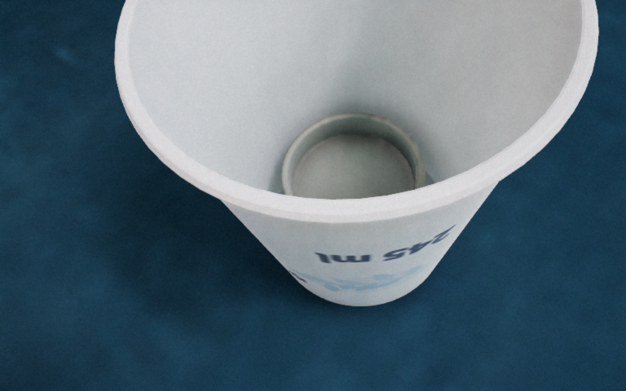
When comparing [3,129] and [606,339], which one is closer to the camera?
[606,339]

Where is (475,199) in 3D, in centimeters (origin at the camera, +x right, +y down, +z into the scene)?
(2.6, 0.1, 7.5)

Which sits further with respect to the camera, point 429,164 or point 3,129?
point 3,129

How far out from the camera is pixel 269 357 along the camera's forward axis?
0.444ft

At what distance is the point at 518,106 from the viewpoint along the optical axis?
0.091 m

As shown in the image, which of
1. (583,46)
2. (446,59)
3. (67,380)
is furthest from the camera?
(67,380)

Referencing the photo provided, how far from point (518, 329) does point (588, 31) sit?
9.0cm

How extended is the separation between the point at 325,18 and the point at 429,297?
0.269 feet

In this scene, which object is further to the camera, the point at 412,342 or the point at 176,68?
the point at 412,342

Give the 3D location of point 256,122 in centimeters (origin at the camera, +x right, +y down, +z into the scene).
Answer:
(-1.5, -1.9, 12.8)

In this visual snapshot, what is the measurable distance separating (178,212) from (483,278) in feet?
0.324

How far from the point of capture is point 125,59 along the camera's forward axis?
0.242 ft

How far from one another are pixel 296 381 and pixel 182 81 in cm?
8.5

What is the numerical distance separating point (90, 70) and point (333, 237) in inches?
6.43

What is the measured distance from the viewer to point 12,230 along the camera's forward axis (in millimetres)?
163

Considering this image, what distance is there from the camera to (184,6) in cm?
9.2

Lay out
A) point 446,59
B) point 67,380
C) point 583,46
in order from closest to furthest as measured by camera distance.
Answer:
point 583,46 → point 446,59 → point 67,380

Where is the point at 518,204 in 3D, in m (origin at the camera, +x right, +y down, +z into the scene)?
(0.064, 0.003, 0.149)

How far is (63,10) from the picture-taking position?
21.3 cm

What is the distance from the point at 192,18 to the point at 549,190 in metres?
0.117

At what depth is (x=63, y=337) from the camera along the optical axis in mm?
144

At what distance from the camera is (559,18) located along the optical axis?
76 millimetres

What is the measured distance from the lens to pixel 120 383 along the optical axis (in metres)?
0.136
